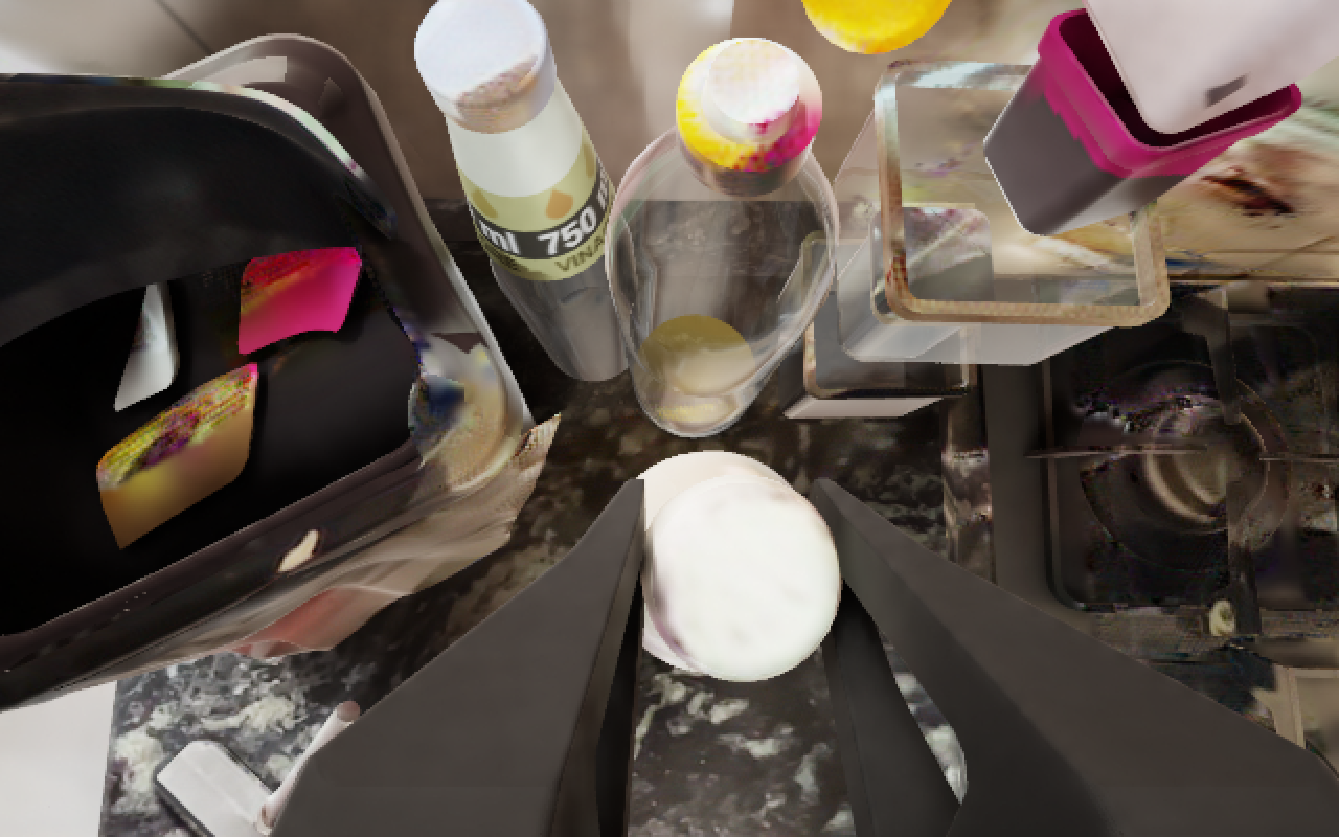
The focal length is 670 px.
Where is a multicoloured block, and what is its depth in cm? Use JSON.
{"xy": [203, 453], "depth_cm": 26.4}
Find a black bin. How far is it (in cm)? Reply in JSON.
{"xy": [218, 187], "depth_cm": 19.1}
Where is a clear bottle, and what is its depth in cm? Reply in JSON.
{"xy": [712, 291], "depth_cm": 17.4}
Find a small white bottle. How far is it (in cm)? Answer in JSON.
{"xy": [731, 593], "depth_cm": 9.8}
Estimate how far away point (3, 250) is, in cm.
18.1
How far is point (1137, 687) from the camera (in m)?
0.056
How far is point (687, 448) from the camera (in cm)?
39.8
